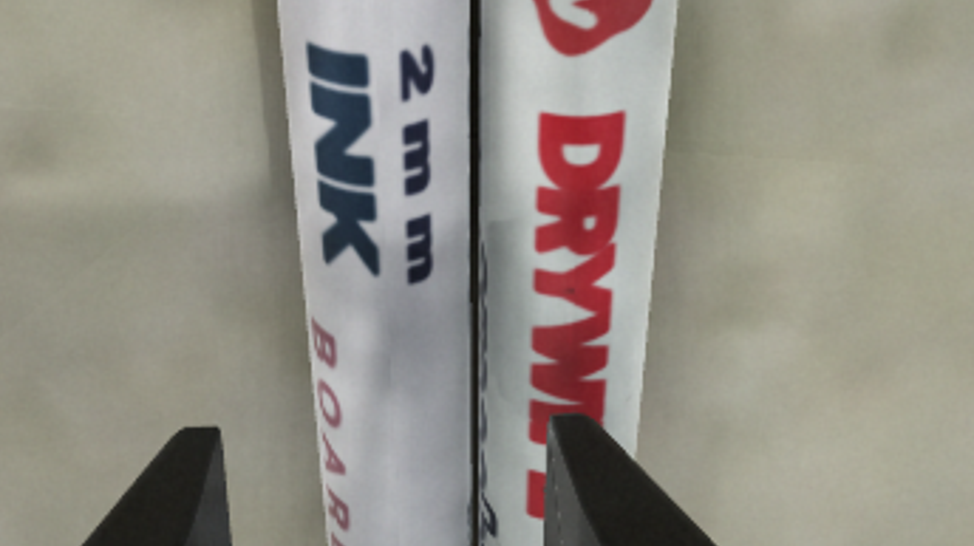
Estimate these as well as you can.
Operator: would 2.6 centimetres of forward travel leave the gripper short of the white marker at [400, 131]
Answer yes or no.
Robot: No.
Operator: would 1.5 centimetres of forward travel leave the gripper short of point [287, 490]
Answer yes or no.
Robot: Yes.
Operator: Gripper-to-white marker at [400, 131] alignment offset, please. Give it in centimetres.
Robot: 0.1 centimetres to the right and 2.4 centimetres up should do it.
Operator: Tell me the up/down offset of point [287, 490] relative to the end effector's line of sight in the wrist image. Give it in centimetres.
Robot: Around 3.2 centimetres down, I think.
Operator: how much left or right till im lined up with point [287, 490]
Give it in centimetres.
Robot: Estimate: 0.9 centimetres to the left.
